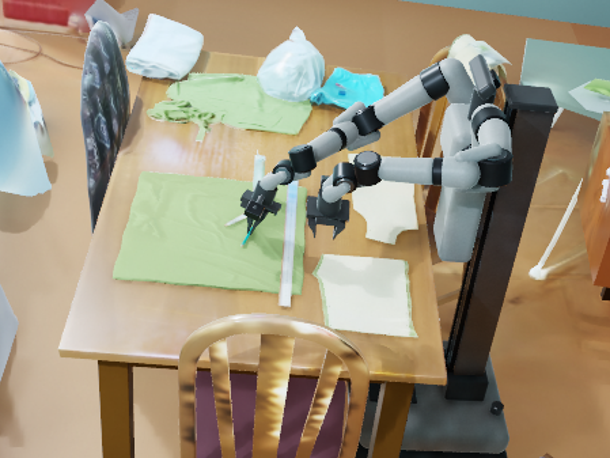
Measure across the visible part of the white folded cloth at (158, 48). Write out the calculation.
Actual span ~ 19.9 cm
Edge pixels: (138, 41), (195, 62)
Apparent span = sqrt((195 - 138)**2 + (62 - 41)**2) = 61 px
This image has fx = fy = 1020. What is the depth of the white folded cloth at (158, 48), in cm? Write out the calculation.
Depth = focal length * actual span / apparent span = 1020 * 19.9 / 61 = 332.8 cm
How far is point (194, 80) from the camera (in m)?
3.32
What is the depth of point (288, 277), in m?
2.62
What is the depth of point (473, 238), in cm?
283.2
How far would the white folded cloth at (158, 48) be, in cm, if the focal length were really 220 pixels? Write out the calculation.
Depth = focal length * actual span / apparent span = 220 * 19.9 / 61 = 71.8 cm
